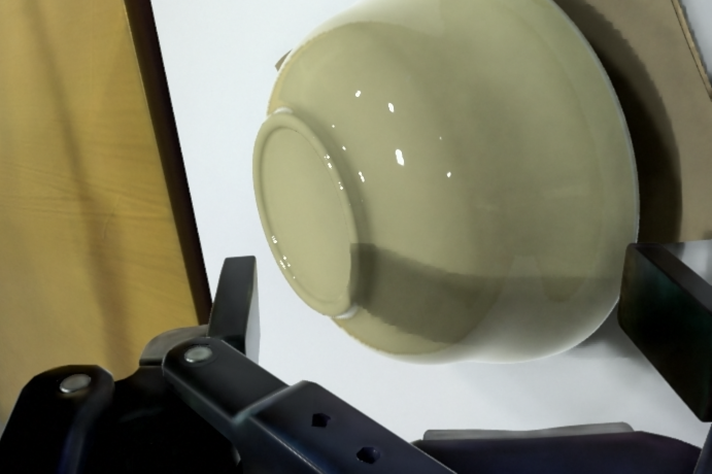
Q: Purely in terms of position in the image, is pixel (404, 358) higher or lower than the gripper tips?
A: lower
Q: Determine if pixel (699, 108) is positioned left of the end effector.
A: no
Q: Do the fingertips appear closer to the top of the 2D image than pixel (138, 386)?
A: yes
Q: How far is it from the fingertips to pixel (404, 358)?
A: 3.8 cm
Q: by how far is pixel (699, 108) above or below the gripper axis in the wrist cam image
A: up: 3.7 cm
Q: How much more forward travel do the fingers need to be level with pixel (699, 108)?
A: 1.1 cm
